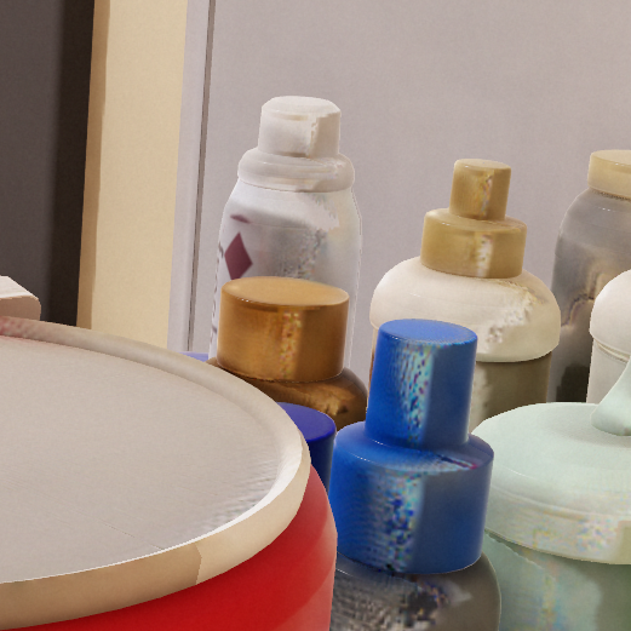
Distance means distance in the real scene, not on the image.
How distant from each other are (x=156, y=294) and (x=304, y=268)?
1.359 m

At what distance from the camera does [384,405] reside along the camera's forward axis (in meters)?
0.321

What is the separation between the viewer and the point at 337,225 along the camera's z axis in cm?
52.0

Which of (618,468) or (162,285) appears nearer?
(618,468)

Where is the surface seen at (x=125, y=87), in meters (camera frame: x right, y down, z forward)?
(-0.205, -0.245, 1.851)

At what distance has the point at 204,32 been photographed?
0.681 m

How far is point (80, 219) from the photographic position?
190.0 cm

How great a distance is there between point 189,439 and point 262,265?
314 mm

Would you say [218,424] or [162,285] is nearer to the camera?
[218,424]

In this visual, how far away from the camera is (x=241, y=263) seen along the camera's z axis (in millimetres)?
523

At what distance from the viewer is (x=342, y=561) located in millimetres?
326

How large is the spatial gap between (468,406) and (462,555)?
2.8 centimetres

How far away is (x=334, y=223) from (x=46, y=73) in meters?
1.364

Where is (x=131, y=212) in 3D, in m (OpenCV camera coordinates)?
(-0.200, -0.112, 1.872)

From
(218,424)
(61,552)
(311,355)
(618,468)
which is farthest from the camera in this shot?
(311,355)

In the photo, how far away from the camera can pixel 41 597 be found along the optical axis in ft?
0.518

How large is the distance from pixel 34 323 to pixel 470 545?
0.115 m

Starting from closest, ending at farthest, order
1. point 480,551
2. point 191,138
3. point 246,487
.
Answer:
point 246,487 → point 480,551 → point 191,138

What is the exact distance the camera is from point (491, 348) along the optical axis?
42.9 centimetres

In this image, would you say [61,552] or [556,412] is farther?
[556,412]

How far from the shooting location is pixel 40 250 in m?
1.878

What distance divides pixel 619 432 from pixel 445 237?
9.0 centimetres

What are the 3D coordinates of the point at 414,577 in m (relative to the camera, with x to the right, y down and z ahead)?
(0.019, 0.049, 0.321)
